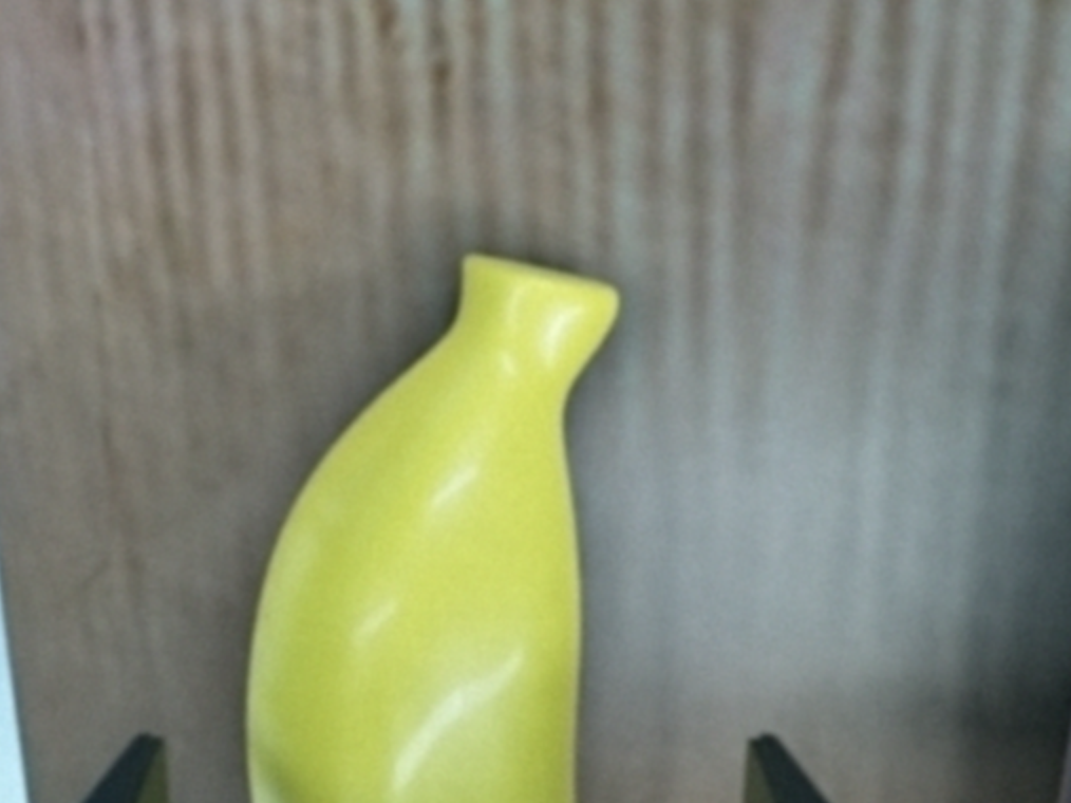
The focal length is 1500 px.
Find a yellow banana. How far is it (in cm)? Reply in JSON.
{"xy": [411, 701], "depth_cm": 13.9}
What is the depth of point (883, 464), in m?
0.166
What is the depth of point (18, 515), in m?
0.169
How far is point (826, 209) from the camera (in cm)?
15.8
